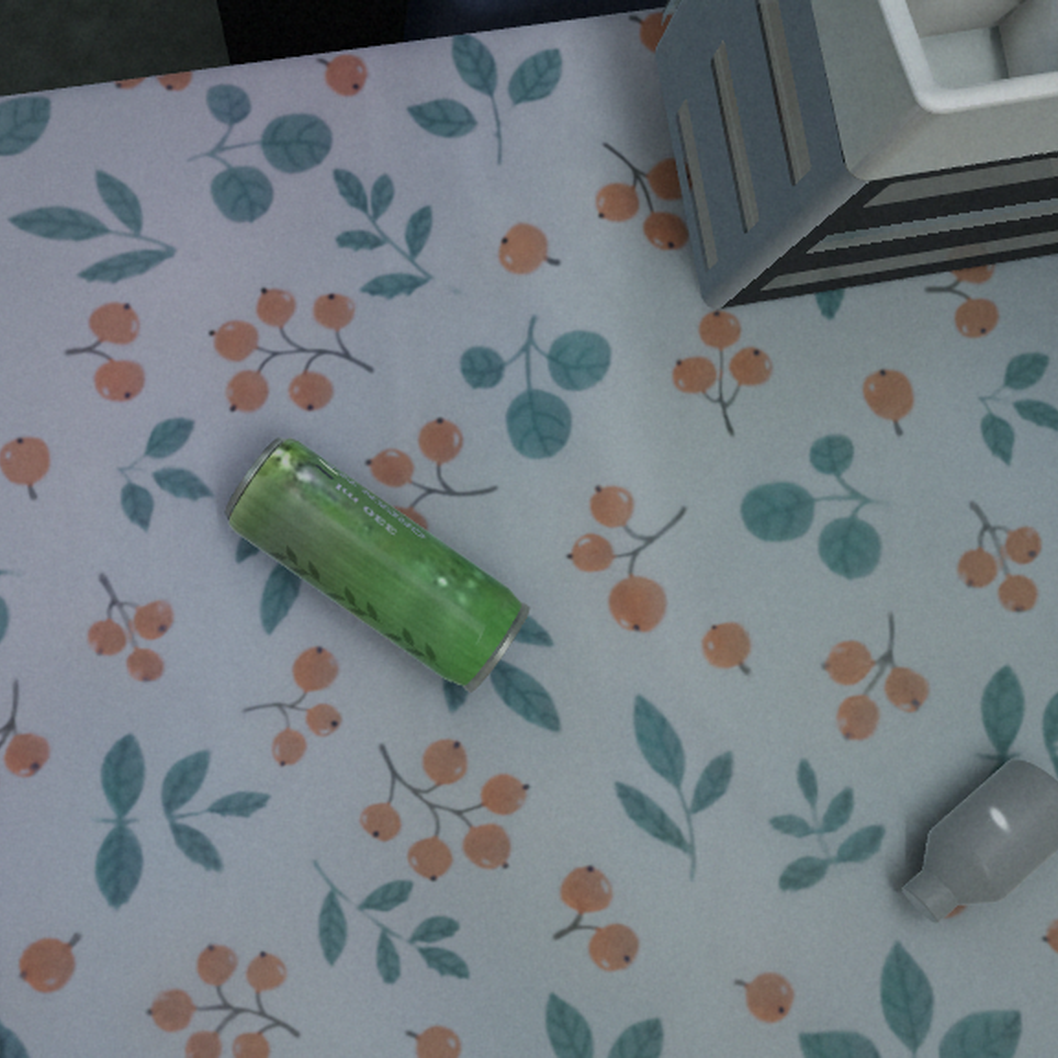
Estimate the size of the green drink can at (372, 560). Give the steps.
True size ≈ 15.0 cm
Edges: (246, 472), (505, 653)
Apparent size = √((505 - 246)² + (653 - 472)²) = 316 px
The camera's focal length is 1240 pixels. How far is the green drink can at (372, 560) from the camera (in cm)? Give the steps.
Depth = focal length · true size / apparent size = 1240 · 15.0 / 316 = 58.9 cm
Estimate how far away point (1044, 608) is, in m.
0.650
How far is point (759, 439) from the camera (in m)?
0.652
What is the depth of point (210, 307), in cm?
64.9
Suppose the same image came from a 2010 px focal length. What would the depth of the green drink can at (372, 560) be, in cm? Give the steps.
Depth = focal length · true size / apparent size = 2010 · 15.0 / 316 = 95.4 cm
